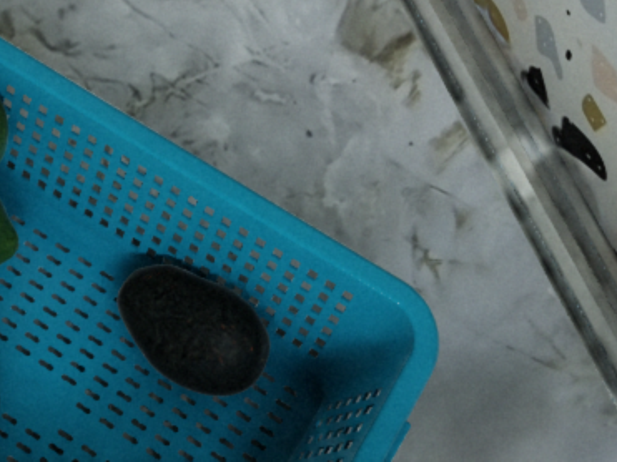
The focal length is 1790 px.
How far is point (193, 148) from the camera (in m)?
1.061
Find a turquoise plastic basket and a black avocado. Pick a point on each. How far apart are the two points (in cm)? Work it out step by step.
Turquoise plastic basket: pixel (378, 331), depth: about 93.7 cm
Black avocado: pixel (203, 336), depth: about 95.3 cm
Offset in the image plane: about 9.1 cm
Depth offset = 95.3 - 93.7 = 1.6 cm
Total distance = sqrt(offset in the image plane^2 + depth offset^2) = sqrt(9.1^2 + 1.6^2) = 9.2 cm
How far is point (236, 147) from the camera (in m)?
1.064
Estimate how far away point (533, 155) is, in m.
1.130
